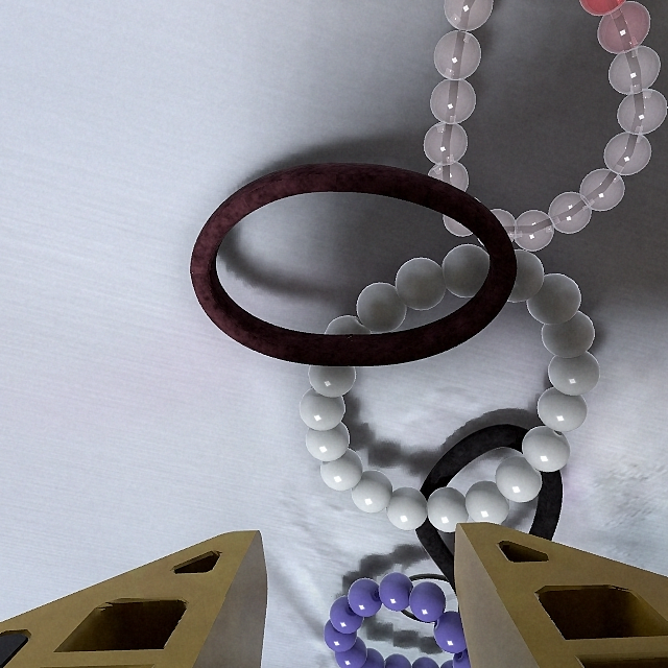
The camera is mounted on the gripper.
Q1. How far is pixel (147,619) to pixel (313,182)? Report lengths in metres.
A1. 0.070 metres.

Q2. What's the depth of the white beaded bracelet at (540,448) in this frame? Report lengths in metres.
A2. 0.129 metres.

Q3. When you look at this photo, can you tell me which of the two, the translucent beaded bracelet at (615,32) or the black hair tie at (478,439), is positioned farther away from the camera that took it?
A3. The black hair tie.

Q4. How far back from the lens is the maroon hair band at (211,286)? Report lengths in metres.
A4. 0.113 metres.

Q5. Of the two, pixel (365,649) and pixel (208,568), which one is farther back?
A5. Pixel (365,649).

